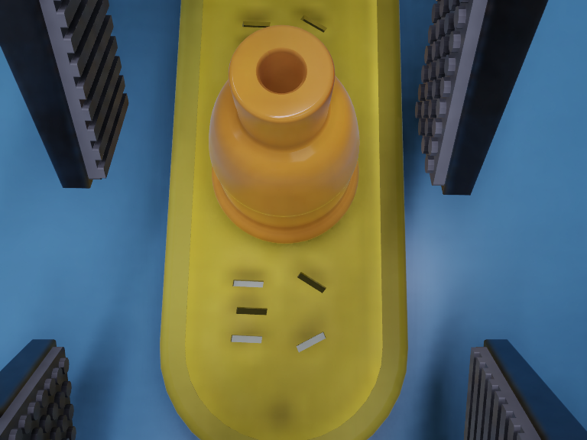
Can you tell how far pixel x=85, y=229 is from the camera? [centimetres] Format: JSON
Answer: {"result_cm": 19}
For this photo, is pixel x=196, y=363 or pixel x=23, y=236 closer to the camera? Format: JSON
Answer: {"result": "pixel x=196, y=363"}
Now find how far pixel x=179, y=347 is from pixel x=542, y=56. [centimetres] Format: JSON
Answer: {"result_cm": 14}
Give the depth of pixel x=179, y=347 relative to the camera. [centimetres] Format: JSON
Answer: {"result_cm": 15}
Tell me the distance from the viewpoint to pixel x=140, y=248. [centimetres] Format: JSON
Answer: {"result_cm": 19}
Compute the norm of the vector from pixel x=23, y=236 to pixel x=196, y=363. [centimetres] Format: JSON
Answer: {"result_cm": 7}
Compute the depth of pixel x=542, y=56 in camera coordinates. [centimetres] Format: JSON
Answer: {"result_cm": 20}
